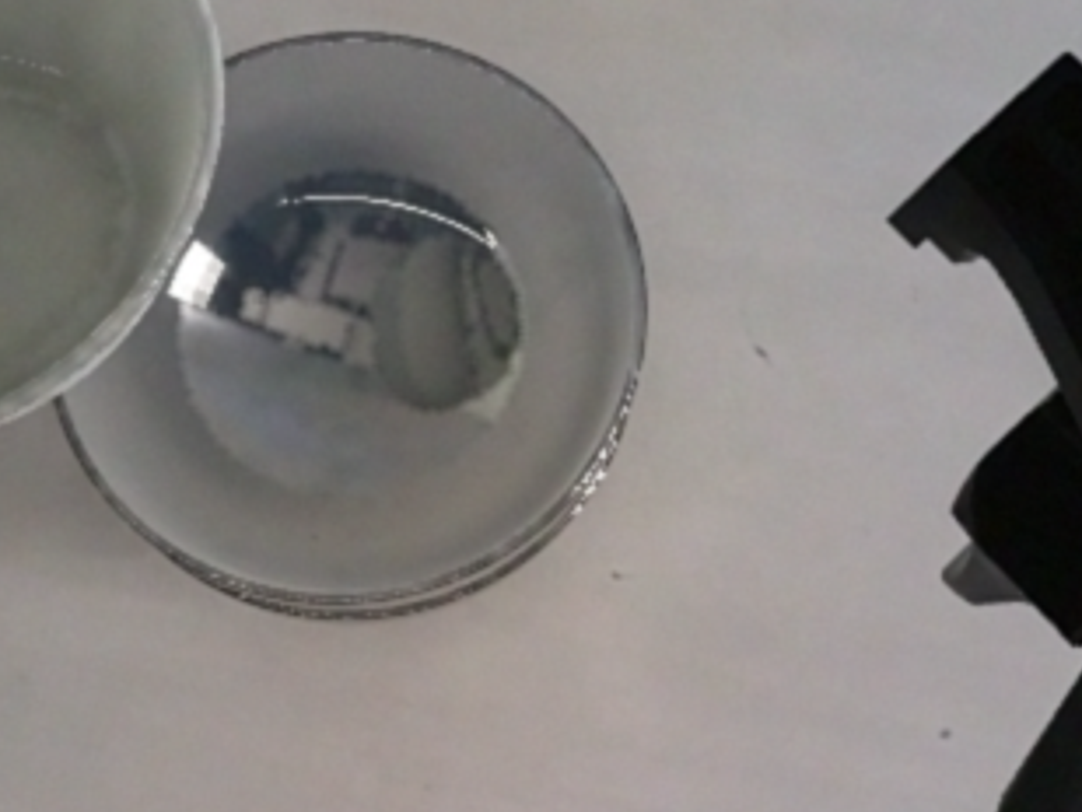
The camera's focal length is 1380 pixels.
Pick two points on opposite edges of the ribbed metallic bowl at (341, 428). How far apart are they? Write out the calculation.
True span ≈ 14.0 cm
Opposite edges: (246, 594), (507, 72)
Apparent span = sqrt((507 - 246)^2 + (594 - 72)^2) = 584 px
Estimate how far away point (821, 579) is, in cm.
39.6
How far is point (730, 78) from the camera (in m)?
0.438
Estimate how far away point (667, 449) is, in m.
0.407
